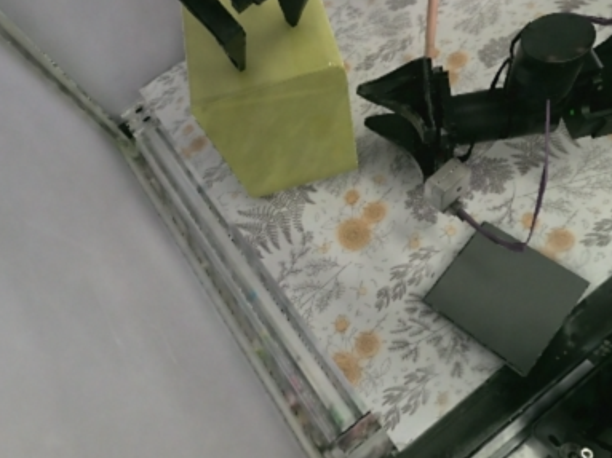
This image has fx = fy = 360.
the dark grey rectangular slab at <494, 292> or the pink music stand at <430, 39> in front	dark grey rectangular slab
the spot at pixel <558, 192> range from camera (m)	0.441
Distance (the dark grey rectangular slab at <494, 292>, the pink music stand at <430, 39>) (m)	0.350
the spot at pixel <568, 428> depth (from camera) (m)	0.324
